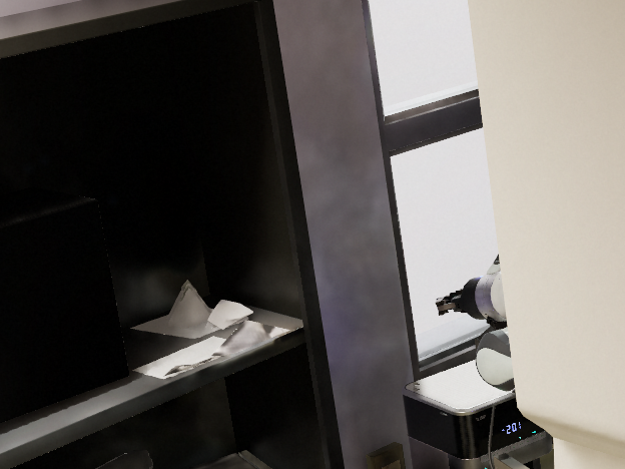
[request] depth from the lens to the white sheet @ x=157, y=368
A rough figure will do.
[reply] about 2.2 metres
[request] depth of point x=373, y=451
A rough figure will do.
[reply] about 2.8 metres
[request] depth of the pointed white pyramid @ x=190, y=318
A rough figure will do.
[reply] about 2.4 metres
